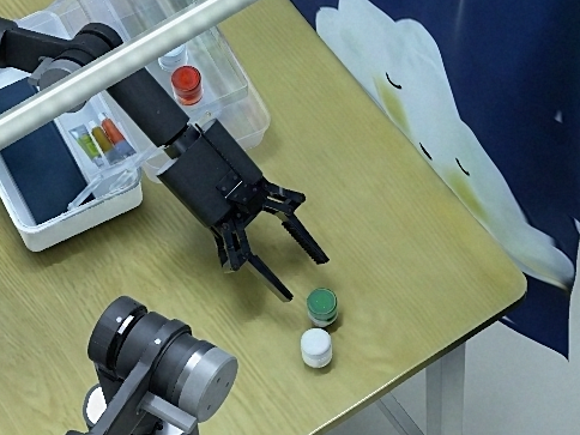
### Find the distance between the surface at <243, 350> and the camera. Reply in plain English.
The surface at <243, 350> lies at roughly 2.56 m from the camera.

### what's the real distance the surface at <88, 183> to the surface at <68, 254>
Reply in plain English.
As the crow flies, the surface at <88, 183> to the surface at <68, 254> is 0.08 m.

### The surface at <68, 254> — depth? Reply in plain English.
Seen from the camera, the surface at <68, 254> lies at a depth of 2.64 m.

